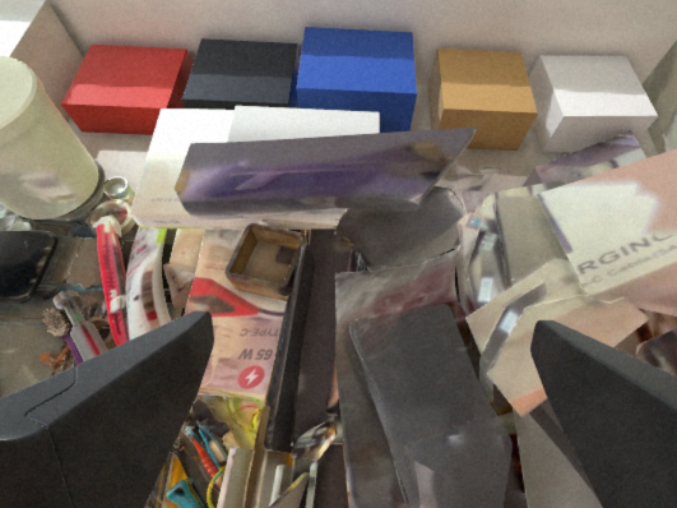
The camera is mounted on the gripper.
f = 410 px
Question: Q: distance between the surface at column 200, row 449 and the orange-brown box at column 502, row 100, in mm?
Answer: ~449 mm

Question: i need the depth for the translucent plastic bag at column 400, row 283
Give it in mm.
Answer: ~304 mm

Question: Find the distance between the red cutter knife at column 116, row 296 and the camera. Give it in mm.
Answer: ~366 mm

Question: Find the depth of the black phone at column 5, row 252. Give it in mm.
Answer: ~397 mm

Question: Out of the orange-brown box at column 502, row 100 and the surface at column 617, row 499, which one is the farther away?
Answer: the orange-brown box at column 502, row 100

